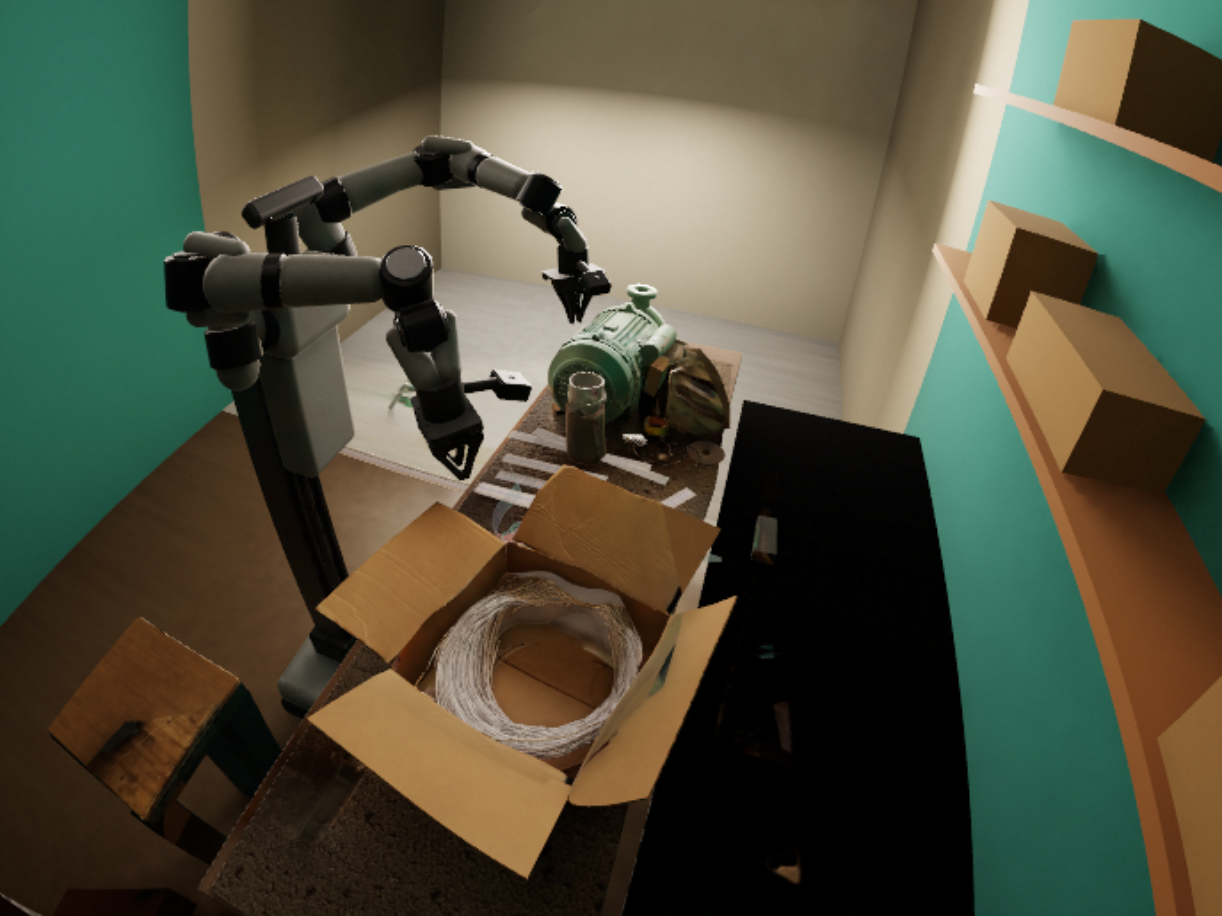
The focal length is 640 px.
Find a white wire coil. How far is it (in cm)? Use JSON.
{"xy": [605, 616], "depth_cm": 93.3}
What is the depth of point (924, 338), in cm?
213.1
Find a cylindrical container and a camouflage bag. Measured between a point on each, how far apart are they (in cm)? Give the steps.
Cylindrical container: at (591, 408), depth ≈ 127.0 cm
Camouflage bag: at (691, 399), depth ≈ 145.2 cm
Gap across the image ≈ 20.1 cm
Depth gap = 145.2 − 127.0 = 18.2 cm
Distance = √(gap across the image² + depth gap²) = √(20.1² + 18.2²) = 27.1 cm
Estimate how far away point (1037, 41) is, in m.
1.303
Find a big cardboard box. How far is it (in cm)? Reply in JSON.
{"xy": [415, 571], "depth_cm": 88.6}
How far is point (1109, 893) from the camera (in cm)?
49.5
